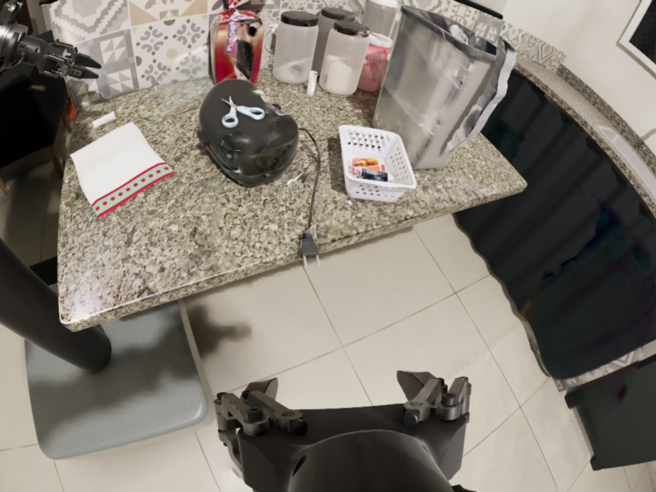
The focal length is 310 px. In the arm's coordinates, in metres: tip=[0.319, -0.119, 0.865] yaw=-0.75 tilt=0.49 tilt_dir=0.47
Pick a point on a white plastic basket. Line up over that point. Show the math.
White plastic basket: at (351, 187)
Spot straight below the gripper: (280, 420)
Gap right in the picture ≈ 0.069 m
Gap up in the picture ≈ 0.301 m
Picture right, in the arm's axes = (cos(yaw), sin(yaw)) = (cos(-0.75), sin(-0.75)) = (0.732, -0.682)
Picture up, in the arm's axes = (-sin(yaw), cos(yaw)) = (0.682, 0.732)
Move = gap right × picture right + gap up × picture up = 0.069 × (0.732, -0.682) + 0.301 × (0.682, 0.732) = (0.256, 0.173) m
New position = tip + move = (0.319, -0.119) + (0.256, 0.173) = (0.575, 0.054) m
Length of the move = √(0.256² + 0.173²) = 0.309 m
Lined up before moving (within 0.02 m)? 0.309 ≥ 0.02, so no
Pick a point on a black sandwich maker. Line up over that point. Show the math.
Black sandwich maker: at (260, 154)
Spot straight below the gripper: (280, 420)
Gap right in the picture ≈ -0.074 m
Gap up in the picture ≈ 0.315 m
Picture right, in the arm's axes = (cos(yaw), sin(yaw)) = (cos(-0.75), sin(-0.75)) = (0.732, -0.682)
Picture up, in the arm's axes = (-sin(yaw), cos(yaw)) = (0.682, 0.732)
Move = gap right × picture right + gap up × picture up = -0.074 × (0.732, -0.682) + 0.315 × (0.682, 0.732) = (0.161, 0.281) m
New position = tip + move = (0.319, -0.119) + (0.161, 0.281) = (0.480, 0.162) m
Length of the move = √(0.161² + 0.281²) = 0.324 m
Lined up before moving (within 0.02 m)? 0.324 ≥ 0.02, so no
